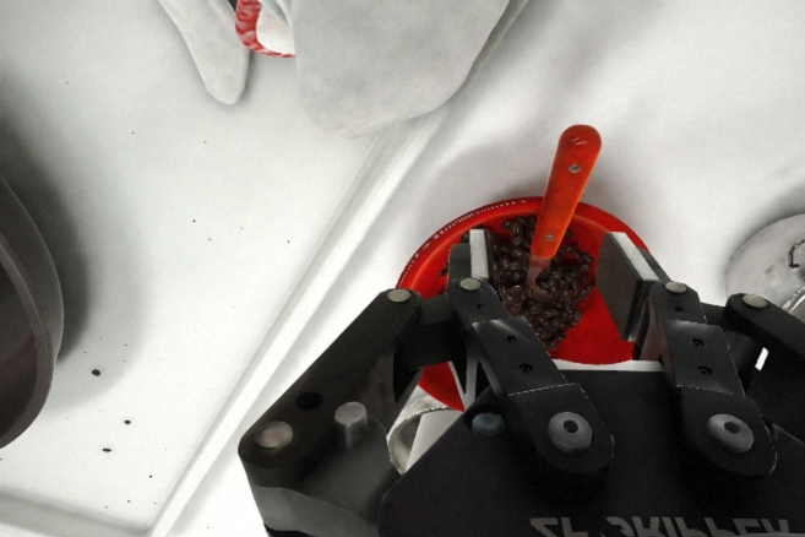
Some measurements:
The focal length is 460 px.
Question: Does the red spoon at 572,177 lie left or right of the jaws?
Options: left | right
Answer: right

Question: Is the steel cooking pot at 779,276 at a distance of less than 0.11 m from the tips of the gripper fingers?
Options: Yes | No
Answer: No

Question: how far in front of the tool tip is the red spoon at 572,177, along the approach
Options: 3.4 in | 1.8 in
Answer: 1.8 in

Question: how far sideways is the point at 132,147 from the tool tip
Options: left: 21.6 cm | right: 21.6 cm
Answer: left: 21.6 cm

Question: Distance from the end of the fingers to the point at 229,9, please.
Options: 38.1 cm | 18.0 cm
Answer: 18.0 cm

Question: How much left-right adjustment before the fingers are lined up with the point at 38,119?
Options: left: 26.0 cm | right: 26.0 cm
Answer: left: 26.0 cm

